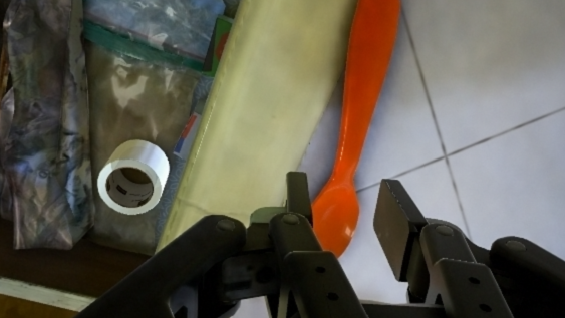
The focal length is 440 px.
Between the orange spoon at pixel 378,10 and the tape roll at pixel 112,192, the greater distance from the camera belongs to the tape roll.
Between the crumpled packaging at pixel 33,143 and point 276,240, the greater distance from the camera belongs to the crumpled packaging at pixel 33,143.
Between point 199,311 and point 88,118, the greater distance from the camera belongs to point 88,118.
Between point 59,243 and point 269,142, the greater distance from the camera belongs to point 59,243.
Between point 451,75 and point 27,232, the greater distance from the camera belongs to point 27,232.
